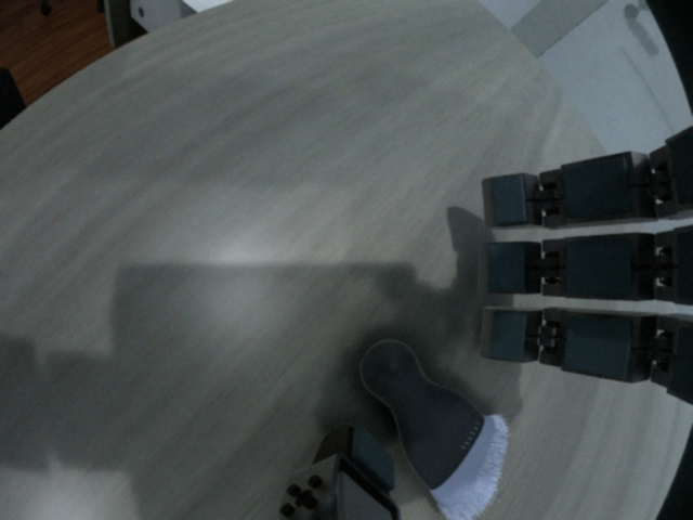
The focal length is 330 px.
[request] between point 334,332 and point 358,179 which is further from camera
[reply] point 358,179
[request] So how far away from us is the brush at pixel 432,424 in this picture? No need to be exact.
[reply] 5 in
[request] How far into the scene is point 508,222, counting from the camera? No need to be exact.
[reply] 5 in
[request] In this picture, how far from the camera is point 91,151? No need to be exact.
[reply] 4 in
